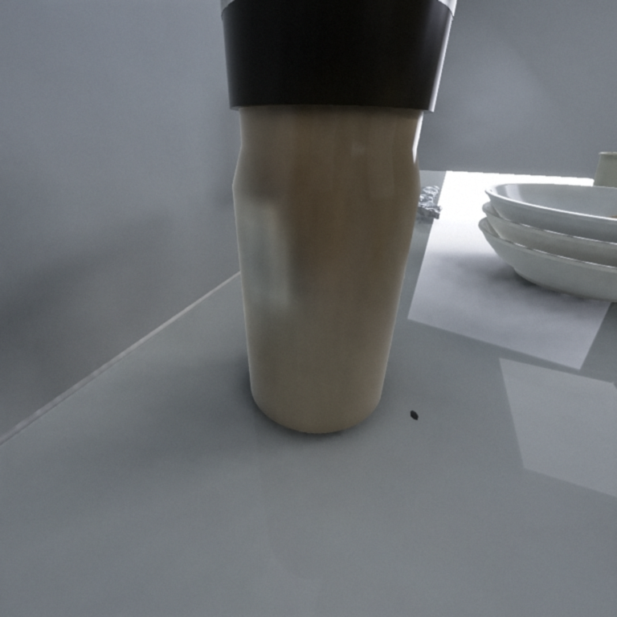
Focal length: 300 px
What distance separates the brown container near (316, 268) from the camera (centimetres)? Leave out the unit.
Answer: 7.8
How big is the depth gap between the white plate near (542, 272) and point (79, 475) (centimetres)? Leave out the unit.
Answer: 10.8
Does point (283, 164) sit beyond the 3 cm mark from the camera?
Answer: yes
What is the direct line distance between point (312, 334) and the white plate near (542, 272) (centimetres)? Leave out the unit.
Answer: 19.8
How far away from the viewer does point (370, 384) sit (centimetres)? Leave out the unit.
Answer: 10.6
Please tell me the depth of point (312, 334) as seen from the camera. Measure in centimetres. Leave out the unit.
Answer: 8.8
